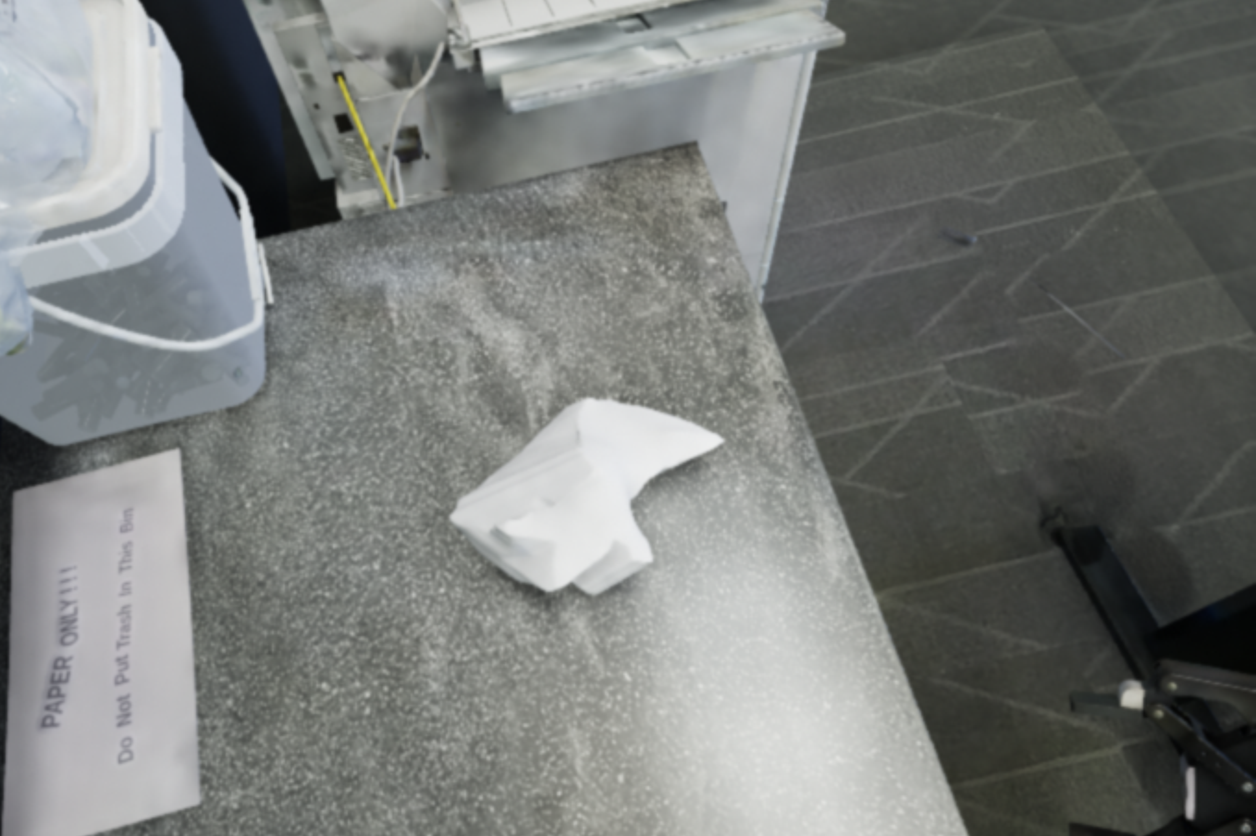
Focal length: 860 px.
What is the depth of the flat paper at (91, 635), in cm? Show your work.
Physical size ≈ 26.8 cm
Edge pixels: (84, 473), (100, 832)
Apparent size = √((100 - 84)² + (832 - 473)²) = 359 px
Distance from the camera = focal length × physical size / apparent size = 860 × 26.8 / 359 = 64.2 cm
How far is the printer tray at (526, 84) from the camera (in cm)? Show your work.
Physical size ≈ 28.6 cm
Edge pixels: (503, 94), (832, 25)
Apparent size = √((832 - 503)² + (94 - 25)²) = 336 px
Distance from the camera = focal length × physical size / apparent size = 860 × 28.6 / 336 = 73.2 cm
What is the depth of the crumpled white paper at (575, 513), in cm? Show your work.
Physical size ≈ 16.6 cm
Edge pixels: (507, 573), (682, 419)
Apparent size = √((682 - 507)² + (573 - 419)²) = 233 px
Distance from the camera = focal length × physical size / apparent size = 860 × 16.6 / 233 = 61.3 cm
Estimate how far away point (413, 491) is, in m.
0.65
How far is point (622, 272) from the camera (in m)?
0.72
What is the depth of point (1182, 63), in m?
1.88
